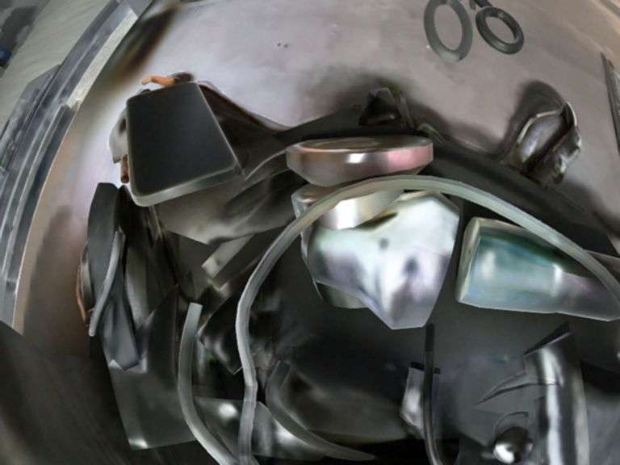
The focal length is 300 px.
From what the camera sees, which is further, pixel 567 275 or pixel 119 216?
pixel 119 216

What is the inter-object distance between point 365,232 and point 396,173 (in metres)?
0.034

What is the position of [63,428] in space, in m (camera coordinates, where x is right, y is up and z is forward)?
(-0.171, -0.136, 0.127)

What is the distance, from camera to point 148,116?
0.216 meters

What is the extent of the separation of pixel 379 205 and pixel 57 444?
10.08 inches

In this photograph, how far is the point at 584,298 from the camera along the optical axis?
118 millimetres

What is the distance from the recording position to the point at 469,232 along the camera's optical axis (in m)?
0.162

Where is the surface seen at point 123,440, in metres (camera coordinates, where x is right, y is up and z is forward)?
(-0.140, -0.156, 0.158)

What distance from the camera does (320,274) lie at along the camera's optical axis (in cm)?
16.0

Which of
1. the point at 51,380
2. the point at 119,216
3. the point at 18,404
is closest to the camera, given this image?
the point at 18,404

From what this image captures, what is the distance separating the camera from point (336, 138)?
0.666ft

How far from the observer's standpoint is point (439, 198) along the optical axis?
14.0cm

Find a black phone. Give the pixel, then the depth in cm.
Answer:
[190, 140], 19.9 cm

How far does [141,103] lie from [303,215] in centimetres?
20.3

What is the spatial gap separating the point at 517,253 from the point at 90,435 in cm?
29.6

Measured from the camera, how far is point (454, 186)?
12.9 centimetres

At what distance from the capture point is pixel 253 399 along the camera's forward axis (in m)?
0.150

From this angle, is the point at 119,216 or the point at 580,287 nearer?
the point at 580,287
